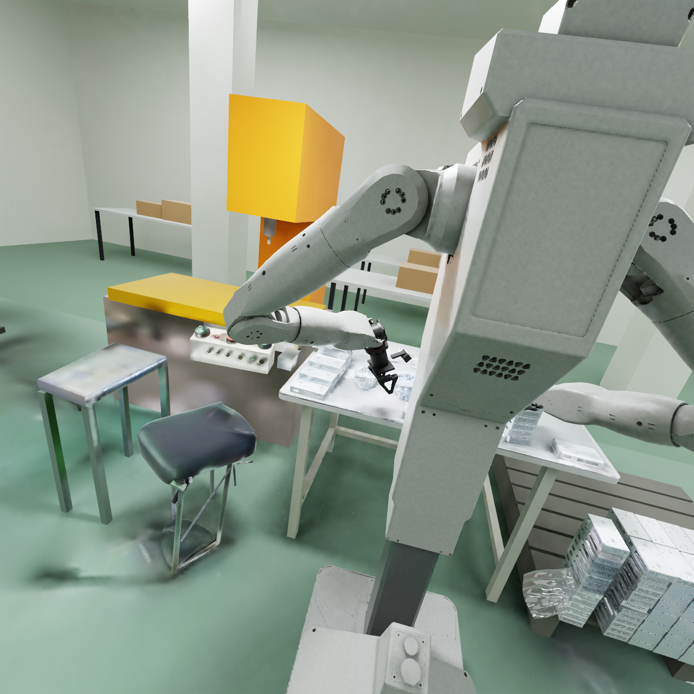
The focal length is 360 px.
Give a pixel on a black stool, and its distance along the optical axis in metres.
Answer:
(197, 434), 1.382 metres

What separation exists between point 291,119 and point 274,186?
0.940 ft

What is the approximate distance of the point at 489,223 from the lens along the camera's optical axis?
0.440 metres

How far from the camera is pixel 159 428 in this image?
4.527ft

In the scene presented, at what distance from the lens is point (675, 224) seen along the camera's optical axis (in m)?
0.575

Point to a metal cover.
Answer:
(588,455)

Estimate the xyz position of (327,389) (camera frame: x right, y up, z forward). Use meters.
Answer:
(-0.076, -0.160, 1.365)

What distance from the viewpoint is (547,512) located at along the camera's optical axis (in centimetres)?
185.3

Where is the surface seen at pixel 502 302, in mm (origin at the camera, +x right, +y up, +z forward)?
(206, 59, 473)

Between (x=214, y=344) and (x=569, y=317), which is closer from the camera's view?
(x=569, y=317)

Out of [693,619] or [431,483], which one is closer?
[431,483]

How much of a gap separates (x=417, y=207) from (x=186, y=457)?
3.723ft

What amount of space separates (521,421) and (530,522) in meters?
0.448

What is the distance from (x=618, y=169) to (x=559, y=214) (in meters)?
0.070

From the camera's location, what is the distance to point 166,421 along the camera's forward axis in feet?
4.676

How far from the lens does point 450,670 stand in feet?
3.077

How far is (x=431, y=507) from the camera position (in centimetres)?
81.9

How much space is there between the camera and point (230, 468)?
4.610 feet

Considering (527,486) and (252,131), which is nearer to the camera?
(252,131)
